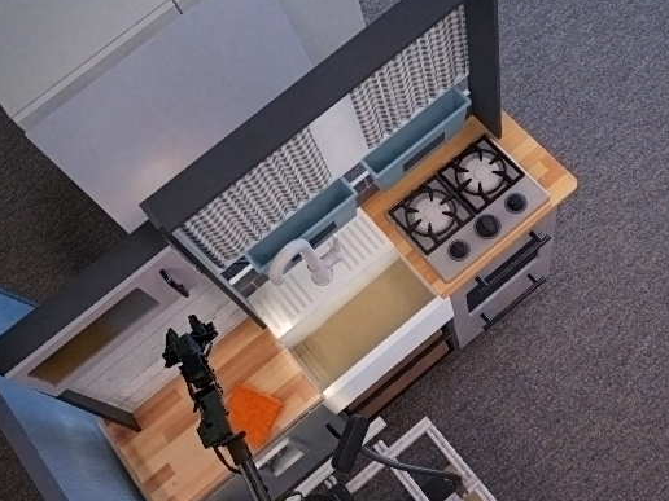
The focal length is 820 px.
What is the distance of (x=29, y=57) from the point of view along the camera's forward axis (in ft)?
6.28

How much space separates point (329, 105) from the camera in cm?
132.0

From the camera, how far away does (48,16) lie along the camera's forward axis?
6.383 feet

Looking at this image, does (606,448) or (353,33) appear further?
(353,33)

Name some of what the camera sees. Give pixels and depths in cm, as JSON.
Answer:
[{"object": "microwave door", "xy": [55, 359], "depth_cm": 135.0}, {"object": "tap spout", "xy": [276, 272], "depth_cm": 158.0}]

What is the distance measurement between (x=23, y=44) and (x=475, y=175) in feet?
3.54

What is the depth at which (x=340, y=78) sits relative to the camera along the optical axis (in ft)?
4.36

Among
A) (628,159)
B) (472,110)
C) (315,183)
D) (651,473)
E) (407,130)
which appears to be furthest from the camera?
(628,159)

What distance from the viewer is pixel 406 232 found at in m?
1.76

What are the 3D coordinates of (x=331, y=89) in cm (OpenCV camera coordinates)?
(-0.5, -25.9, 132.5)

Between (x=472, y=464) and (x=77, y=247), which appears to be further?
(x=77, y=247)

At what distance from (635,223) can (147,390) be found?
1361 millimetres

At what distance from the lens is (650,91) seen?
235.1 cm

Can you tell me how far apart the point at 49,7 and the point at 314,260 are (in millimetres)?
907

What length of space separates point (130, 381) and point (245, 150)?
1.966ft

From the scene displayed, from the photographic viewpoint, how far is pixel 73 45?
6.234 ft

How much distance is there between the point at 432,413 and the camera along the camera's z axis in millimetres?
2162

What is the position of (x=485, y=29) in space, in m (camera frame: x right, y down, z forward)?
(0.271, -0.397, 1.461)
